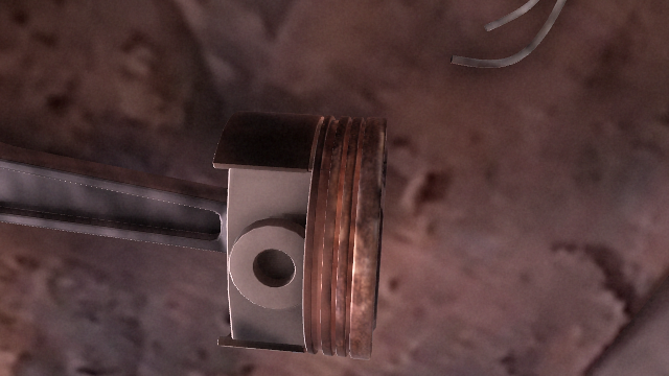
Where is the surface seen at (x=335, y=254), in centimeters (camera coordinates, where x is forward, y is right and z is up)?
(15.9, 0.0, -1.6)

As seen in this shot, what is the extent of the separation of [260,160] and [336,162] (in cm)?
1.9

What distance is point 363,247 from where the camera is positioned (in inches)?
6.16

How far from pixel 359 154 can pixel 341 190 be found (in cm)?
1.2

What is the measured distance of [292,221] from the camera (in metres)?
0.169

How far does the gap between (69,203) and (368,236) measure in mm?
98

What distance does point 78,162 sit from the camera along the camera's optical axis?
0.646ft

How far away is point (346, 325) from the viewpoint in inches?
6.52

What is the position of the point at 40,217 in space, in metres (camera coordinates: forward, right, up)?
(0.194, -0.089, -0.009)

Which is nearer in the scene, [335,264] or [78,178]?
[335,264]

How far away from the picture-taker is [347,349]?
0.176 metres

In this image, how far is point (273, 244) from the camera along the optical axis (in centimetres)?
16.7

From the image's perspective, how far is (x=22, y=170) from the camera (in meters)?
0.189

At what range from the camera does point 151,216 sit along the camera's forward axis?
0.195 metres

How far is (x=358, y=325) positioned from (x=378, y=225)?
2.7 centimetres
